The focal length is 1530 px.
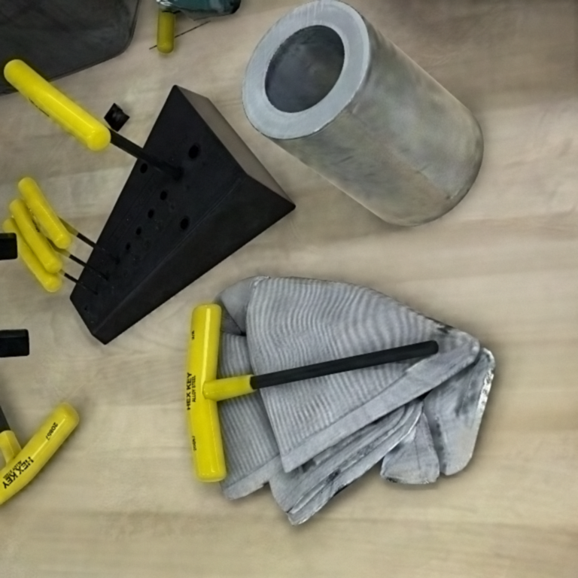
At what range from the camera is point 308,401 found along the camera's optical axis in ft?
3.441

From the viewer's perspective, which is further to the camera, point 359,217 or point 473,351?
point 359,217

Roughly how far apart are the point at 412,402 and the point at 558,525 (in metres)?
0.133

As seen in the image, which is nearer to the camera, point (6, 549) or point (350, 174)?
point (350, 174)

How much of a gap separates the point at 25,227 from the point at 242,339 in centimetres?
18.7

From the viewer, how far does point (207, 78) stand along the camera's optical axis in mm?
1268

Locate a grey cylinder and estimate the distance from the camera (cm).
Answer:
(418, 148), 101.9 cm

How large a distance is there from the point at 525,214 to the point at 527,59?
12.1 centimetres

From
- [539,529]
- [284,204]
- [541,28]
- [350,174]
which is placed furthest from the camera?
[284,204]

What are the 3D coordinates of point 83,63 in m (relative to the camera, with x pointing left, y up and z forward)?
(0.183, 0.200, 1.356)

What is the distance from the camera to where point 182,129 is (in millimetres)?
1198

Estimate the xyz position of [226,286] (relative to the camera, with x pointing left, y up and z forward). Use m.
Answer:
(0.048, 0.002, 1.176)

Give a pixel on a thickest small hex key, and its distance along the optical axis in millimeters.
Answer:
(53, 230), 1124 millimeters

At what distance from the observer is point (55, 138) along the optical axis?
135.6cm

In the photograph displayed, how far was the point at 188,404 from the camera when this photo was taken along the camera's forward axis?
109.9cm

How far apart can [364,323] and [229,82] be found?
29.6 cm

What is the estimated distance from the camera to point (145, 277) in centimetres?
119.1

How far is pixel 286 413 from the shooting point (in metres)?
1.056

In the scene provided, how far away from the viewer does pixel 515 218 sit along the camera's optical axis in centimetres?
104.3
